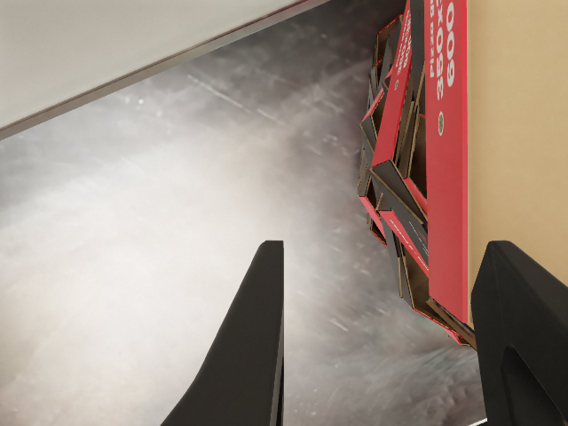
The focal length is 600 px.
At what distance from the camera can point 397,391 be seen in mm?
656

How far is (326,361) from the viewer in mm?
650

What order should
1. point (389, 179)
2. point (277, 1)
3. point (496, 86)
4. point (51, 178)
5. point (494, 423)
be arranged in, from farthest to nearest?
point (51, 178), point (277, 1), point (389, 179), point (496, 86), point (494, 423)

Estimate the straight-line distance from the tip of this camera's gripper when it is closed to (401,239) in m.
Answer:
0.348

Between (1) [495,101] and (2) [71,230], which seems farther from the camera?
(2) [71,230]

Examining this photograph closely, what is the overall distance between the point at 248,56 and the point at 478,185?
1.581 ft

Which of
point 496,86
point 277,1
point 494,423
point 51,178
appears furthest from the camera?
point 51,178

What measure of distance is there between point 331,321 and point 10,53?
39.9 centimetres

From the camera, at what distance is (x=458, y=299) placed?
13.1 cm

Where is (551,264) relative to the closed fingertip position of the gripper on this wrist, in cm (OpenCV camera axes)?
(5.8, 0.5, 7.2)

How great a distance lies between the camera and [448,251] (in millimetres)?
139

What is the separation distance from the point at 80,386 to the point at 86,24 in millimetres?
392

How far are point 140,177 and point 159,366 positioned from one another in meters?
0.203

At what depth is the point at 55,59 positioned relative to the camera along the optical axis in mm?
450

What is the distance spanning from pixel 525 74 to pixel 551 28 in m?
0.014

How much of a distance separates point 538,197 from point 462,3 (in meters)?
0.064

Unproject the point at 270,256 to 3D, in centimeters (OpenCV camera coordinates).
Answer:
(-0.2, 0.6, 8.1)

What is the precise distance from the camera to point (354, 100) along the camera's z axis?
0.618m

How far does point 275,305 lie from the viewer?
69mm

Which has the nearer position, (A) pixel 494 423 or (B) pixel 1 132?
(A) pixel 494 423

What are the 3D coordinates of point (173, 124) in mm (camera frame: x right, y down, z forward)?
(-114, -91, 619)

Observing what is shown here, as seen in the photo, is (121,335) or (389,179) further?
(121,335)

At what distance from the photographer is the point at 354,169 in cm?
62.7

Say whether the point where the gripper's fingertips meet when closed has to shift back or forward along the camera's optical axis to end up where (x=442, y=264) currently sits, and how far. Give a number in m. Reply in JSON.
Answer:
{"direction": "forward", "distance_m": 0.054}

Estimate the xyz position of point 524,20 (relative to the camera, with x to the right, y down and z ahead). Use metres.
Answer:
(0.065, -0.052, 0.162)

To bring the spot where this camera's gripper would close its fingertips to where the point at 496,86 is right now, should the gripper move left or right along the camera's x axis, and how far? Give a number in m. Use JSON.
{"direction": "right", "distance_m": 0.043}

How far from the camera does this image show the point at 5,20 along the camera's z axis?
450 millimetres
